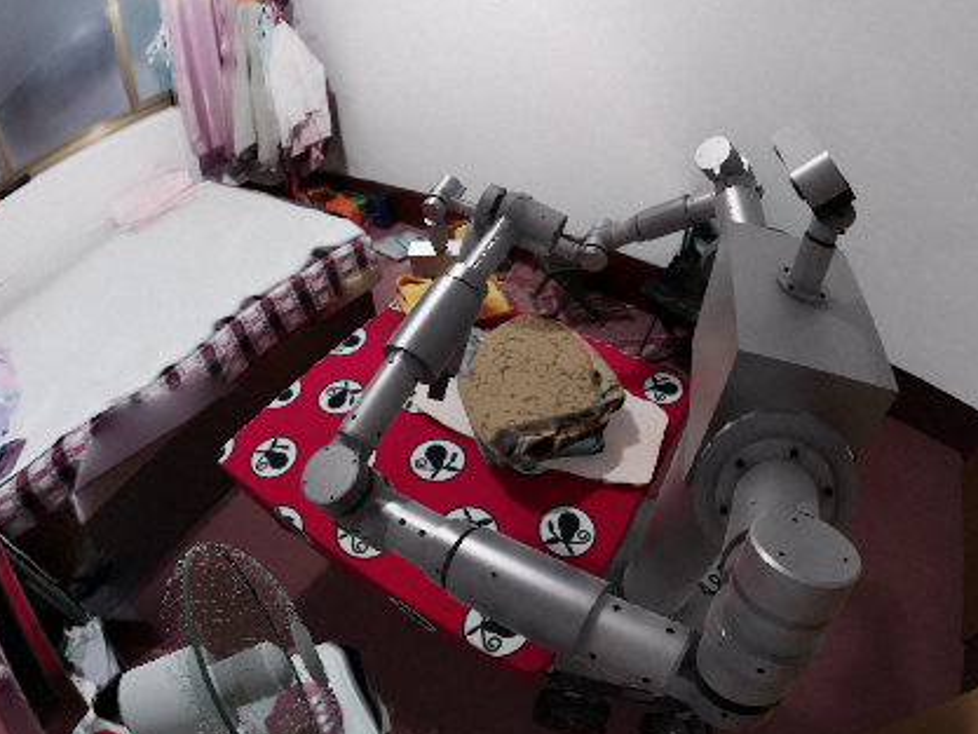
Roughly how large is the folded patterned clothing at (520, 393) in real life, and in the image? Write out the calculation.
Real span ≈ 31.2 cm
Edges: (469, 419), (600, 354)
Span in the image = √((600 − 469)² + (419 − 354)²) = 146 px
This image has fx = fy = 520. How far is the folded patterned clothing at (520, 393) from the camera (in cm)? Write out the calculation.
Distance from the camera = focal length × real span / span in the image = 520 × 31.2 / 146 = 111.1 cm
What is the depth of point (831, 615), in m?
0.238
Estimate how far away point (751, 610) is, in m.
0.257
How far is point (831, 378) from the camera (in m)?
0.431
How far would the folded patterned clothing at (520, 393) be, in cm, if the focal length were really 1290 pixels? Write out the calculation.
Distance from the camera = focal length × real span / span in the image = 1290 × 31.2 / 146 = 275.7 cm
